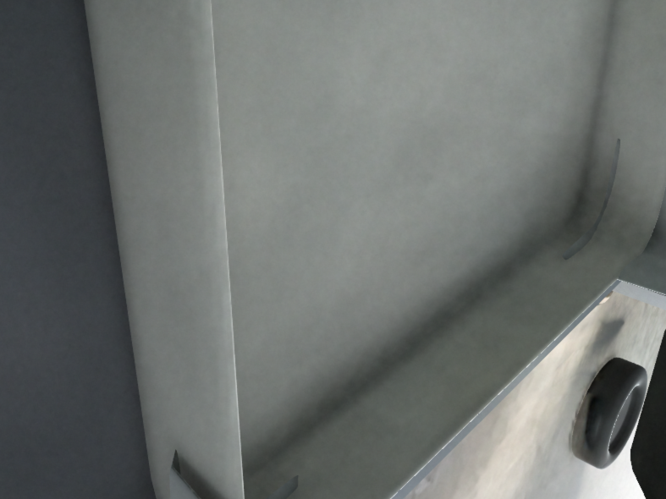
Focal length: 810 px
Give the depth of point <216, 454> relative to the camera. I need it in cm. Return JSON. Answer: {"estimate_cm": 22.5}
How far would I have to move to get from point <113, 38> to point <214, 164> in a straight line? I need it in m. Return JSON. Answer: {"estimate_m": 0.040}
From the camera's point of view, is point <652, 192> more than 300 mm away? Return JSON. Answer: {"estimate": true}
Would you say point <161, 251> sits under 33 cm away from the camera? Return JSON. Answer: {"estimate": true}
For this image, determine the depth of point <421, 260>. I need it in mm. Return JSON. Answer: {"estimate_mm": 362}
